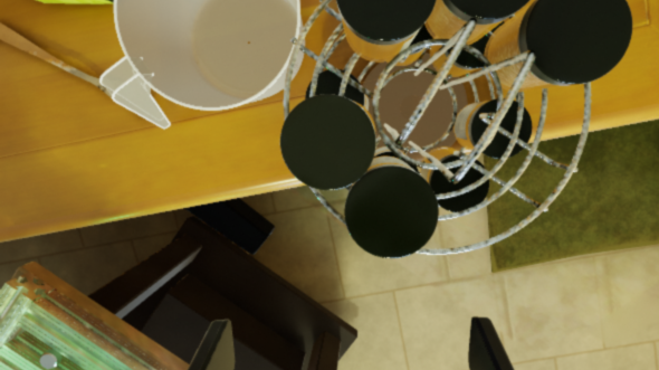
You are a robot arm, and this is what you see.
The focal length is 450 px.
- the wire spice rack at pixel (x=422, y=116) from gripper fingertips (millimeters): 283
- horizontal and vertical TCP correction for the plastic measuring cup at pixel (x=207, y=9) (millimeters): 140 to the left; 129 up
- the spot at pixel (x=172, y=132) distance from fingertips (millimeters): 340
- vertical TCP jog to the spot at pixel (x=95, y=131) in wrist frame (millimeters): 16 up
- axial distance tip to the plastic measuring cup (millimeters): 304
- the spot at pixel (x=95, y=131) L/R of the gripper: left
